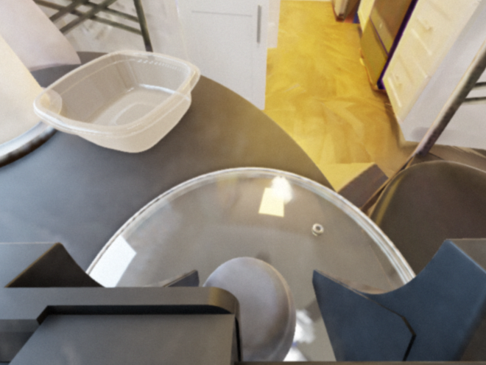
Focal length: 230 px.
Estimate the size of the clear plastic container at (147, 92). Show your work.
Physical span ~ 16.1 cm
Opposite edges: (63, 76), (182, 116)
Span in pixels = sqrt((182 - 63)**2 + (116 - 76)**2) = 126 px
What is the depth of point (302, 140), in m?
1.323
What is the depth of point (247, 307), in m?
0.122
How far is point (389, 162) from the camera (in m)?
1.208
